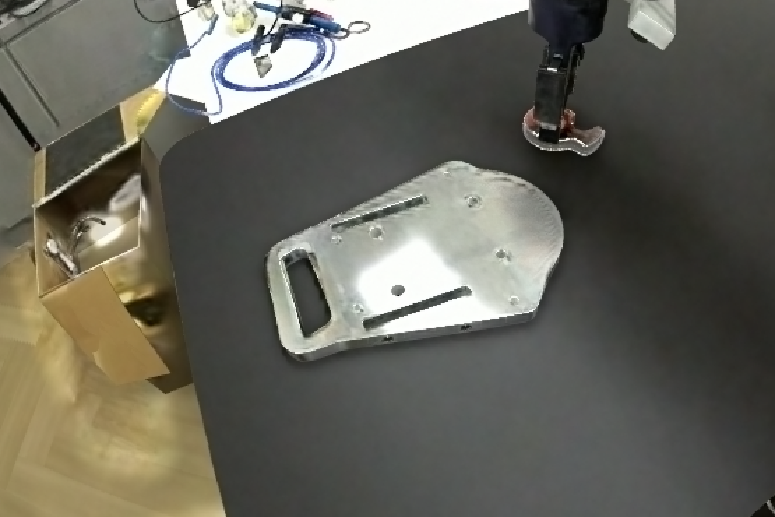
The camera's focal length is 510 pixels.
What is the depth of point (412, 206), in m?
0.517
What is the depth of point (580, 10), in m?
0.380
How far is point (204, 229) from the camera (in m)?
0.573
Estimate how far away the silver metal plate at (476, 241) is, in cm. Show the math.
True size ≈ 28.4 cm
Edge pixels: (268, 281), (562, 228)
Size in the image = √((562 - 268)² + (281 - 228)²) = 299 px
Depth = focal length · true size / size in the image = 510 · 28.4 / 299 = 48.4 cm
